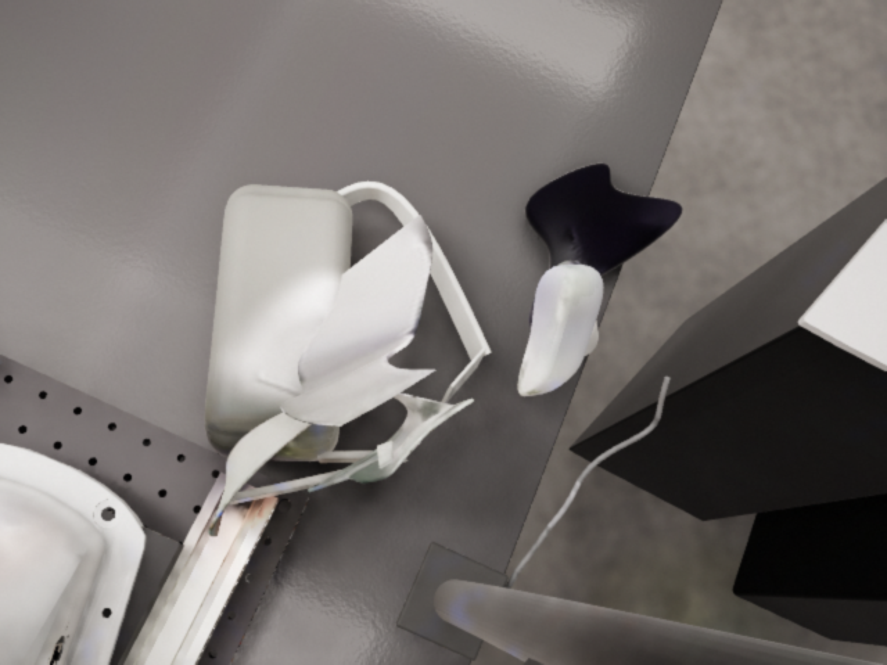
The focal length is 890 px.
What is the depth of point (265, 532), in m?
0.585
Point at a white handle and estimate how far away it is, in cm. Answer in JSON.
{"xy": [542, 370], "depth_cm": 55.1}
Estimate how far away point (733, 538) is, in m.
1.427
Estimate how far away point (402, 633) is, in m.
0.592
